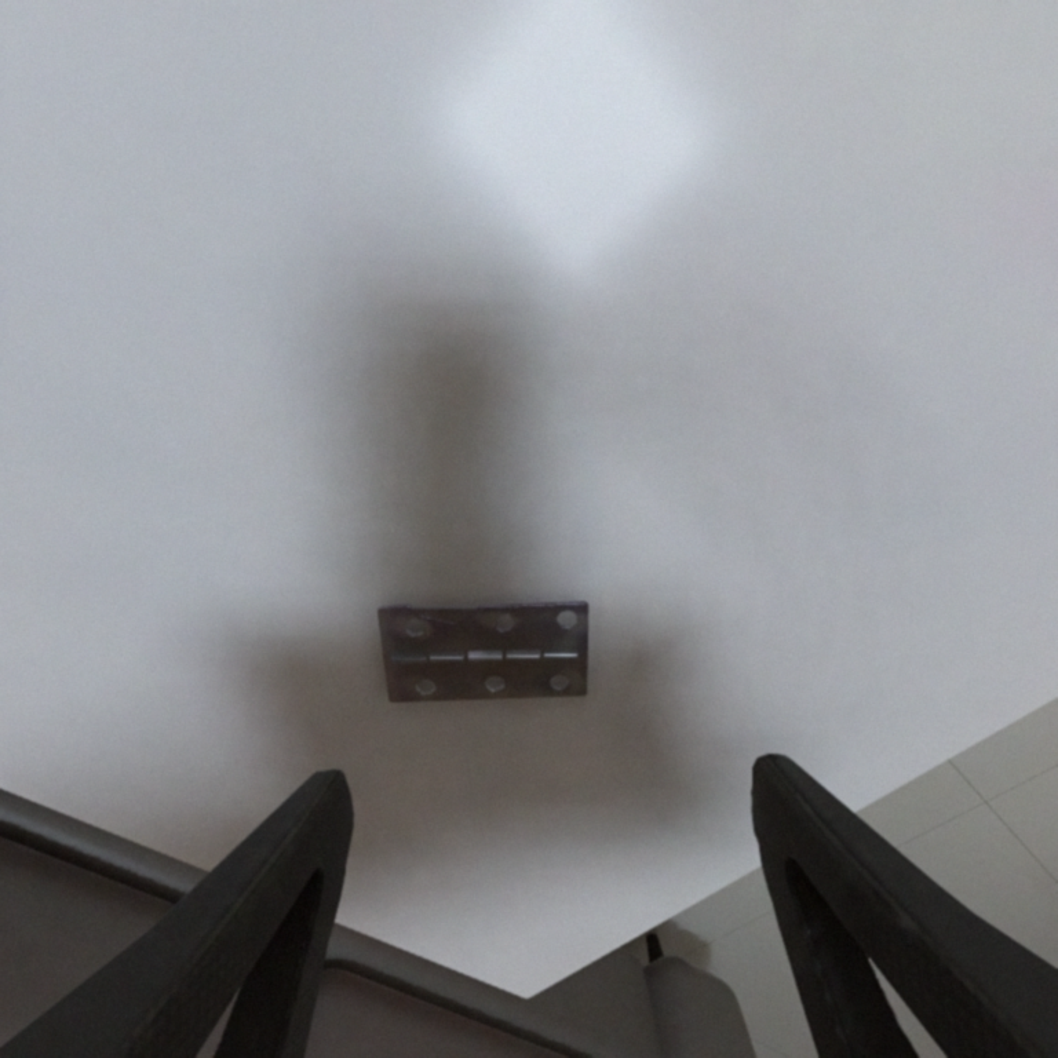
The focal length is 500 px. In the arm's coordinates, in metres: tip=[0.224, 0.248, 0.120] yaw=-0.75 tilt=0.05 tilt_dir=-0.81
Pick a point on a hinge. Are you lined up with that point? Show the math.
Hinge: pixel (452, 631)
Where the gripper would land: (535, 629)
Error right in the image ≈ -0.021 m
Error up in the image ≈ 0.001 m
Image right, in the arm's axes = (cos(yaw), sin(yaw)) = (cos(-0.75), sin(-0.75)) = (0.732, -0.682)
Image up, in the arm's axes = (-sin(yaw), cos(yaw)) = (0.682, 0.732)
Move = error right × image right + error up × image up = -0.021 × (0.732, -0.682) + 0.001 × (0.682, 0.732) = (-0.015, 0.015) m
Goal = tip + move = (0.224, 0.248) + (-0.015, 0.015) = (0.209, 0.263) m
Distance to move = √((-0.015)² + 0.015²) = 0.021 m
Lined up (within 0.02 m)? 0.021 ≥ 0.02, so no
